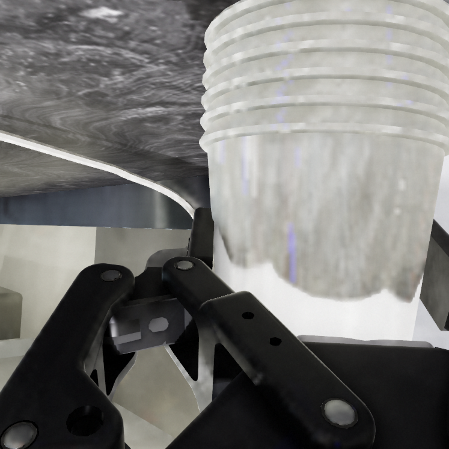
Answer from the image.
<question>How far should I advance the hand so its fingertips are level with the white power cord at (123, 174)? In cm, please.</question>
<answer>37.3</answer>
